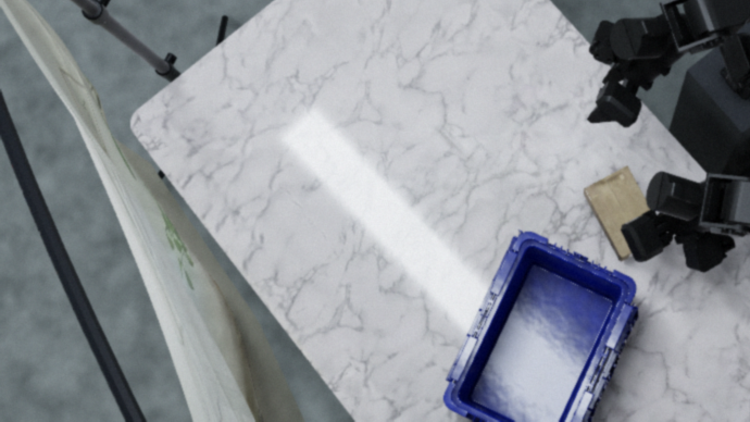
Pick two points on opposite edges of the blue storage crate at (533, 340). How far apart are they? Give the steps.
True span ≈ 22.3 cm
Edges: (477, 314), (611, 376)
Span in the image = √((611 − 477)² + (376 − 314)²) = 148 px
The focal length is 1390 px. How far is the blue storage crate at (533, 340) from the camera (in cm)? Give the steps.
Distance = focal length × true span ÷ span in the image = 1390 × 22.3 ÷ 148 = 209.4 cm
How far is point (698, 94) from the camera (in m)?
2.382
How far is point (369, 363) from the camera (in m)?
2.273
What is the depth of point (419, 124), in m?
2.364
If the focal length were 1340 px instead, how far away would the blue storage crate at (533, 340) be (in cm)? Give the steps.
Distance = focal length × true span ÷ span in the image = 1340 × 22.3 ÷ 148 = 201.9 cm
